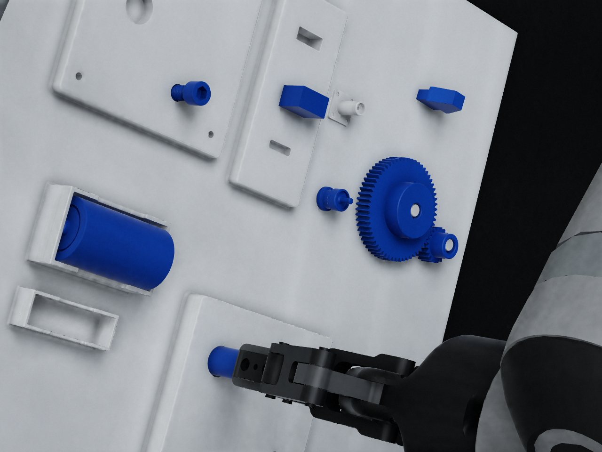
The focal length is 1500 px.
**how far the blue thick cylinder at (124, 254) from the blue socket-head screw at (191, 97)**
Just about 9.0 centimetres.

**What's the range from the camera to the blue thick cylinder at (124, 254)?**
It's about 73.2 centimetres away.

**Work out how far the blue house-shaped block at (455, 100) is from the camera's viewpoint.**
Its depth is about 90.6 centimetres.

